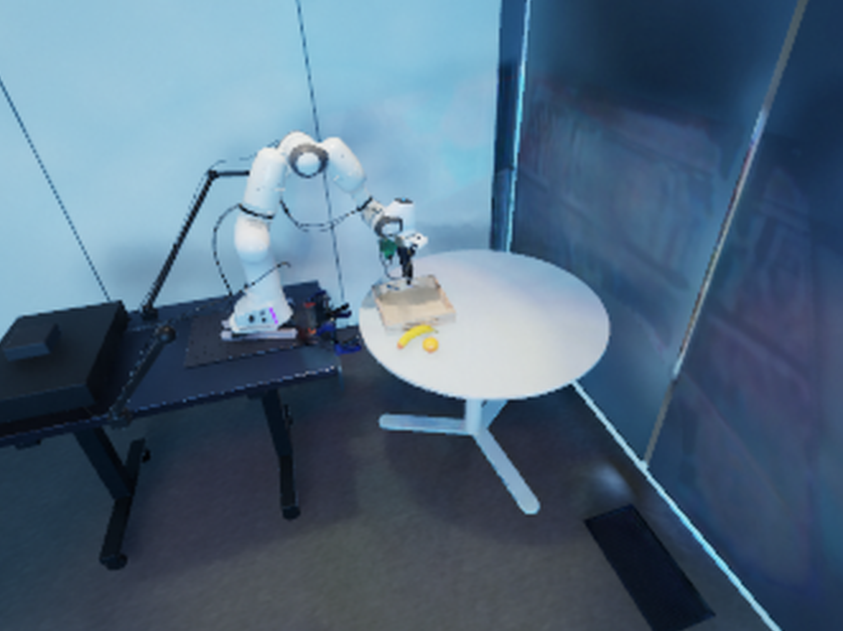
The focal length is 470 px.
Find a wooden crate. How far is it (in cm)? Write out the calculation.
Position in the image: (403, 316)
Edge pixels: (377, 311), (446, 297)
Size in pixels = √((446 − 377)² + (311 − 297)²) = 70 px
Actual size ≈ 29.2 cm
Distance from the camera = focal length × actual size / size in pixels = 470 × 29.2 / 70 = 196.1 cm
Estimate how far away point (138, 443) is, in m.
2.20
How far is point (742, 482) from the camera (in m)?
1.61
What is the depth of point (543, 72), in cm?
231.1
